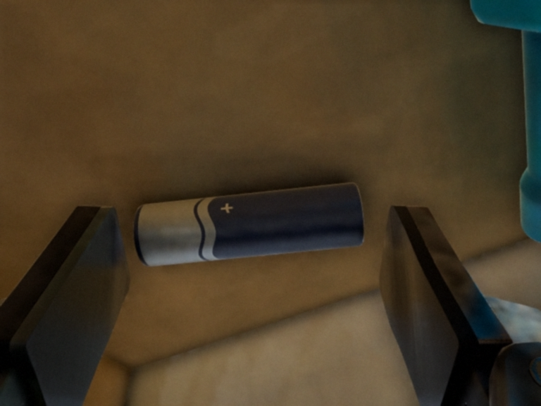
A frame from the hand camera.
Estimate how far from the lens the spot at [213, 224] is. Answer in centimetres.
9.1

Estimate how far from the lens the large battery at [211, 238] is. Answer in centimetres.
9.1

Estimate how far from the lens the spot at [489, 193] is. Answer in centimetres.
10.3

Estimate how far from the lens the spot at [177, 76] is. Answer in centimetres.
8.0

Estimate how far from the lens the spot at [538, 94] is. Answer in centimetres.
7.0

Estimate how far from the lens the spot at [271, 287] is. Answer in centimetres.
12.7

